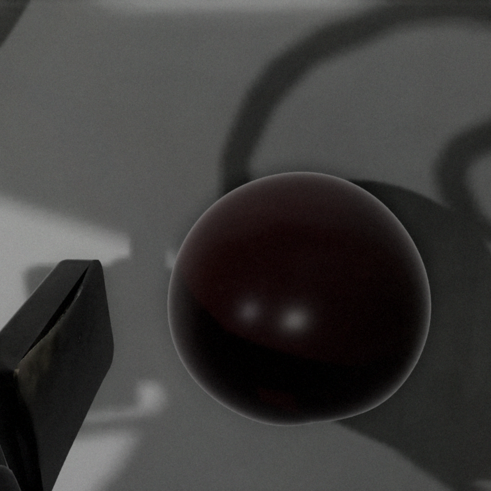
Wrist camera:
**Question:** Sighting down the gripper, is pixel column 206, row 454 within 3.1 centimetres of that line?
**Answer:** no

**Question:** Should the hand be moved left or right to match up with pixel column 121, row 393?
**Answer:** left

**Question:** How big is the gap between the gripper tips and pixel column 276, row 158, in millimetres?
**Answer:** approximately 37 millimetres

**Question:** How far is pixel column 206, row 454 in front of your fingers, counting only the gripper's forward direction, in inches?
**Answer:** approximately 1.1 inches

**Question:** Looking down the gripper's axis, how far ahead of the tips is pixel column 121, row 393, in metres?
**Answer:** approximately 0.030 metres

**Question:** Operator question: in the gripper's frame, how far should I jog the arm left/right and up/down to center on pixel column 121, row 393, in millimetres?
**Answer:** left 53 millimetres and down 51 millimetres

